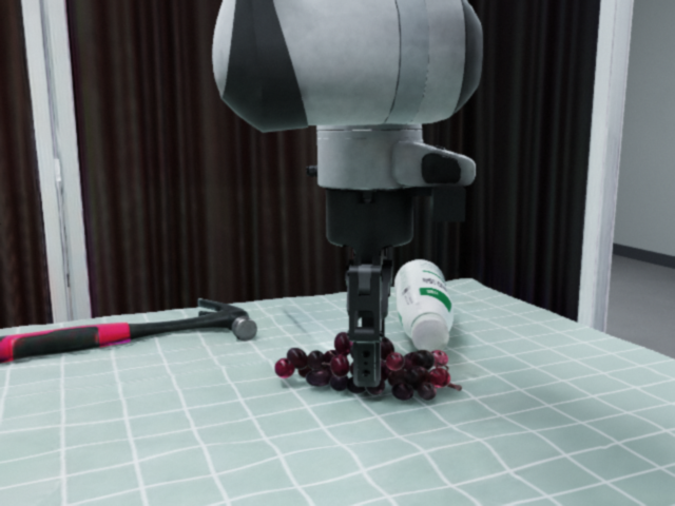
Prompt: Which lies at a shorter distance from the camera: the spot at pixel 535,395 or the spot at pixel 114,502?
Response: the spot at pixel 114,502

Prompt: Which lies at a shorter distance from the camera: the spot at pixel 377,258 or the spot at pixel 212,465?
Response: the spot at pixel 212,465

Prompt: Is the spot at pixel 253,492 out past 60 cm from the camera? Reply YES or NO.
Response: NO

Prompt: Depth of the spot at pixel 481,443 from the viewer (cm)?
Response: 48.7 cm

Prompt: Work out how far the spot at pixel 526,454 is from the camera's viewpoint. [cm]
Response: 47.7 cm

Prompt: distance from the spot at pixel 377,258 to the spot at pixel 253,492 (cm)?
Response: 20.7 cm

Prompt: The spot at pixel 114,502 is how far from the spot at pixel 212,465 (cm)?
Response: 7.0 cm

